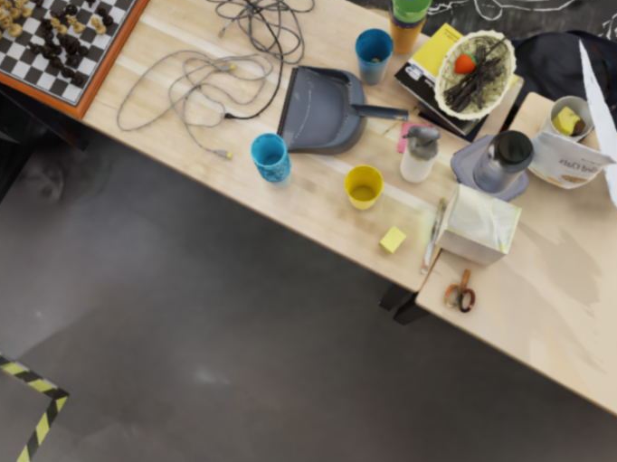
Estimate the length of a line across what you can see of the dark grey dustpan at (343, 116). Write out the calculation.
Actual span ≈ 20.1 cm
Opposite edges: (339, 154), (348, 71)
Apparent span = √((348 − 339)² + (154 − 71)²) = 83 px
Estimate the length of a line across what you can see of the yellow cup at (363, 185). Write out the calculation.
Actual span ≈ 9.0 cm
Opposite edges: (350, 198), (378, 171)
Apparent span = √((378 − 350)² + (198 − 171)²) = 39 px
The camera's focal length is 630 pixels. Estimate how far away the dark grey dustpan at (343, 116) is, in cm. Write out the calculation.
Distance from the camera = focal length × actual span / apparent span = 630 × 20.1 / 83 = 152.6 cm
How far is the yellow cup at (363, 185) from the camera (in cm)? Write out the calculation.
Distance from the camera = focal length × actual span / apparent span = 630 × 9.0 / 39 = 145.4 cm
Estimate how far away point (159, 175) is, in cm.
261.0
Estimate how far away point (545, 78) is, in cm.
173.6
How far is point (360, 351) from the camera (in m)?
2.394
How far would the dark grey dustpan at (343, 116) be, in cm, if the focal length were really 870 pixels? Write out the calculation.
Distance from the camera = focal length × actual span / apparent span = 870 × 20.1 / 83 = 210.7 cm
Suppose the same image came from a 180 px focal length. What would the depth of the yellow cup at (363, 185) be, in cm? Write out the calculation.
Distance from the camera = focal length × actual span / apparent span = 180 × 9.0 / 39 = 41.5 cm
